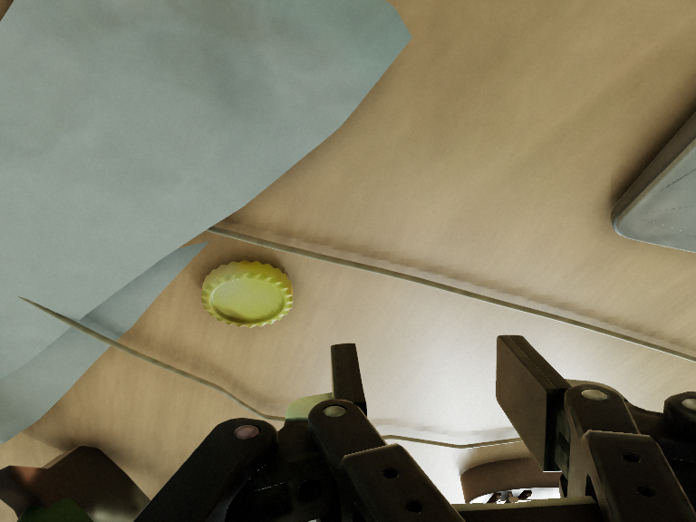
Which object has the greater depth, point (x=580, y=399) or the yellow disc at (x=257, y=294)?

Looks like the yellow disc at (x=257, y=294).

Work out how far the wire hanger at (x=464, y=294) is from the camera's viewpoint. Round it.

It's roughly 21 cm from the lens.

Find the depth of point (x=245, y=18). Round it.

12 cm or so.

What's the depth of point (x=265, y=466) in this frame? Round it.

Around 11 cm.

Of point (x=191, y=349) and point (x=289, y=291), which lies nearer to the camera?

Point (x=289, y=291), by the look of it.

